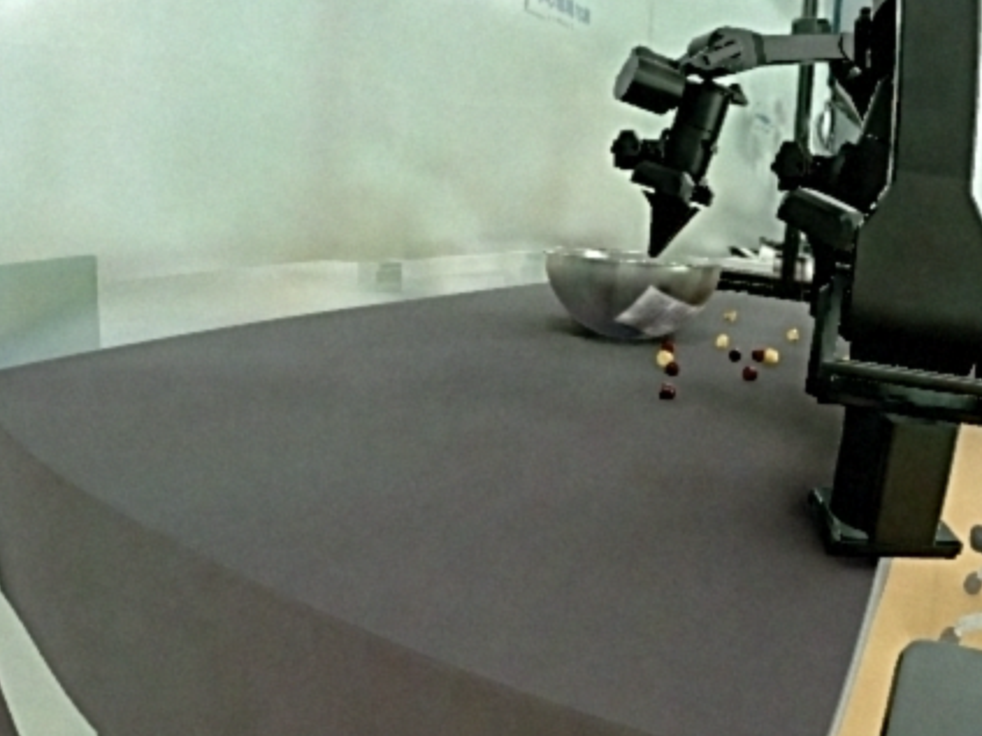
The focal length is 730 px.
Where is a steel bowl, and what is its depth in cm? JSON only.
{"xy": [641, 289], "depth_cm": 74.7}
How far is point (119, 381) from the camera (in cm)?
51.2
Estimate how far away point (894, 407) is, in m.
0.301
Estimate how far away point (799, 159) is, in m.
0.544
